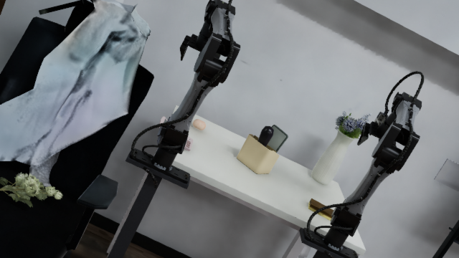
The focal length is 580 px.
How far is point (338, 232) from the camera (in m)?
1.85
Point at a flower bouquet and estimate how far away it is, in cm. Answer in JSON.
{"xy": [23, 188], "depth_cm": 186.1}
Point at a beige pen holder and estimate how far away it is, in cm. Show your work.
Pixel: (257, 158)
Endpoints: (243, 145), (272, 167)
Size in the image = √((272 - 243)² + (167 - 145)²) = 36 px
Actual size ≈ 14.5 cm
Depth = focal length · actual size / size in the image = 580 · 14.5 / 36 = 233.6 cm
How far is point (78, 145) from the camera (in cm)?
204.3
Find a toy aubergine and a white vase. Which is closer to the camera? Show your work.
Toy aubergine: at (266, 137), depth ≈ 218.1 cm
White vase: at (332, 163), depth ≈ 243.5 cm
Comparison: 218.1 < 243.5
Answer: toy aubergine
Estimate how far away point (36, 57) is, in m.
2.06
